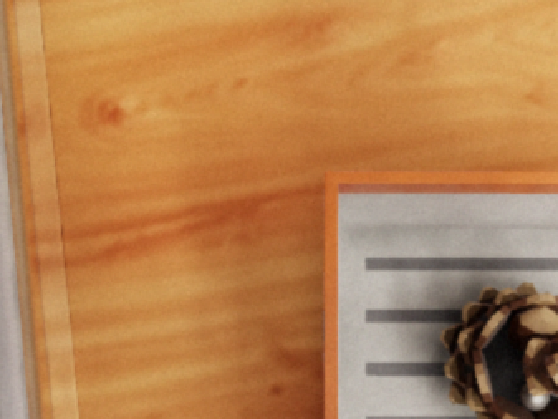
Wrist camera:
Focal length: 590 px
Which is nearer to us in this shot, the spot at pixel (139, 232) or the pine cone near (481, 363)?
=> pine cone near (481, 363)
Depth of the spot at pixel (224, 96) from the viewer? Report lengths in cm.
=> 24.1
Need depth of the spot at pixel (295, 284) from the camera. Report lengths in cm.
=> 22.3
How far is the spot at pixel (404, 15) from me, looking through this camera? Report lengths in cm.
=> 23.9
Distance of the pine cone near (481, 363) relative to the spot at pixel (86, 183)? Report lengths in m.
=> 0.167
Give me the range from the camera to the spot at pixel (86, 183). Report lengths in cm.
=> 24.0
